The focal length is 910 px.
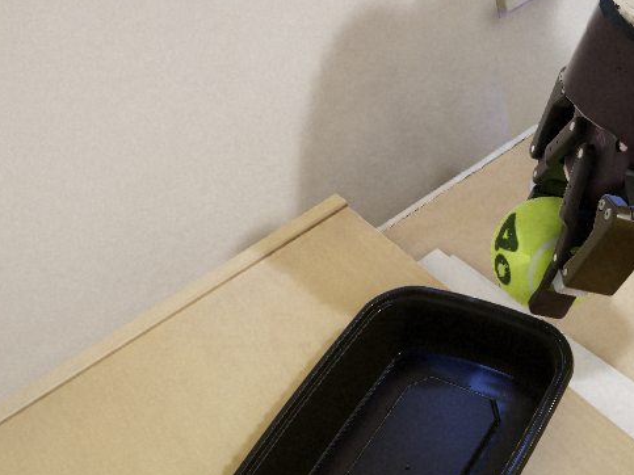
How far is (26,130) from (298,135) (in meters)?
0.24

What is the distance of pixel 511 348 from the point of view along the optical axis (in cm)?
57.6

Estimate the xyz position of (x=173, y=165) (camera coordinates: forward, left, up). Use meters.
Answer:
(0.781, 0.122, 0.061)

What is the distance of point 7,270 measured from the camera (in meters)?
0.75

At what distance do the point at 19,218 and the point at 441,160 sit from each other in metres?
0.43

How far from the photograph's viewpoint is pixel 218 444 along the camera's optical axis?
611 mm

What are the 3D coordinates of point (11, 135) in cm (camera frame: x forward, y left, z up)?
(69.8, 23.2, 7.7)

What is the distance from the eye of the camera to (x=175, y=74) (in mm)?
741

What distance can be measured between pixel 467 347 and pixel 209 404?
0.612ft

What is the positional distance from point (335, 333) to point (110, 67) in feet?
0.89

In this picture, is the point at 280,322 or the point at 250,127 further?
the point at 250,127

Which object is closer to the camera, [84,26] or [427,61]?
[84,26]

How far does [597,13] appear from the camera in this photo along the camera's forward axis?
43.0 cm

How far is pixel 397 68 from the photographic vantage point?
0.85m

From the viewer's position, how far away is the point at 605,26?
0.42 m

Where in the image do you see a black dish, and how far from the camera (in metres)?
(435,457), 0.550 metres

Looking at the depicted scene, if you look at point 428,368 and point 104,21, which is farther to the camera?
point 104,21

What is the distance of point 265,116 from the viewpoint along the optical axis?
31.64 inches
